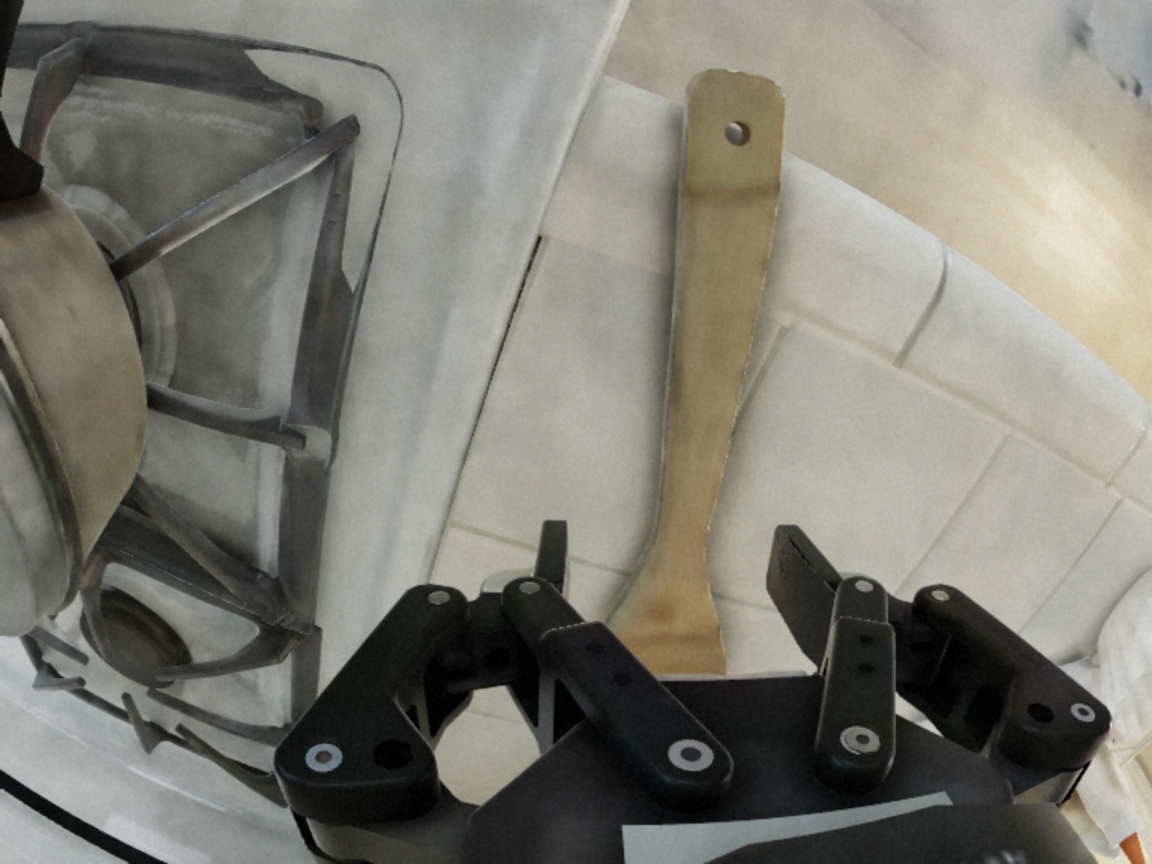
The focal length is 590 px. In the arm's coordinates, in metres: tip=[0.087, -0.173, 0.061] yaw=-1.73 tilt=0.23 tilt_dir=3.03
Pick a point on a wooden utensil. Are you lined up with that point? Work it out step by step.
Wooden utensil: pixel (725, 308)
Spot straight below the gripper: (657, 487)
Offset right in the image ~ 0.013 m
Offset up in the image ~ 0.066 m
Image right, in the arm's axes = (cos(yaw), sin(yaw)) = (cos(-1.73), sin(-1.73)) = (-0.159, -0.987)
Image up, in the arm's axes = (-sin(yaw), cos(yaw)) = (0.987, -0.159)
Move = offset right * image right + offset up * image up = 0.013 * (-0.159, -0.987) + 0.066 * (0.987, -0.159) = (0.063, -0.023) m
Target = tip + move = (0.087, -0.173) + (0.063, -0.023) = (0.150, -0.196) m
Distance to move = sqrt(0.063**2 + (-0.023)**2) = 0.067 m
Lined up (within 0.02 m)? 0.067 >= 0.02, so no
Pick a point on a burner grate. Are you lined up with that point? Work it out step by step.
Burner grate: pixel (132, 530)
Spot straight below the gripper: (657, 487)
Offset right in the image ~ -0.237 m
Offset up in the image ~ -0.046 m
Image right, in the arm's axes = (cos(yaw), sin(yaw)) = (cos(-1.73), sin(-1.73)) = (-0.159, -0.987)
Image up, in the arm's axes = (-sin(yaw), cos(yaw)) = (0.987, -0.159)
Move = offset right * image right + offset up * image up = -0.237 * (-0.159, -0.987) + (-0.046) * (0.987, -0.159) = (-0.008, 0.241) m
Target = tip + move = (0.087, -0.173) + (-0.008, 0.241) = (0.079, 0.068) m
Distance to move = sqrt((-0.008)**2 + 0.241**2) = 0.241 m
Lined up (within 0.02 m)? 0.241 >= 0.02, so no
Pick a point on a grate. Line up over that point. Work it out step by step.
Grate: pixel (309, 648)
Spot straight below the gripper: (657, 487)
Offset right in the image ~ -0.153 m
Offset up in the image ~ -0.112 m
Image right, in the arm's axes = (cos(yaw), sin(yaw)) = (cos(-1.73), sin(-1.73)) = (-0.159, -0.987)
Image up, in the arm's axes = (-sin(yaw), cos(yaw)) = (0.987, -0.159)
Move = offset right * image right + offset up * image up = -0.153 * (-0.159, -0.987) + (-0.112) * (0.987, -0.159) = (-0.086, 0.169) m
Target = tip + move = (0.087, -0.173) + (-0.086, 0.169) = (0.001, -0.004) m
Distance to move = sqrt((-0.086)**2 + 0.169**2) = 0.190 m
Lined up to begin with (within 0.02 m)? 0.190 >= 0.02, so no
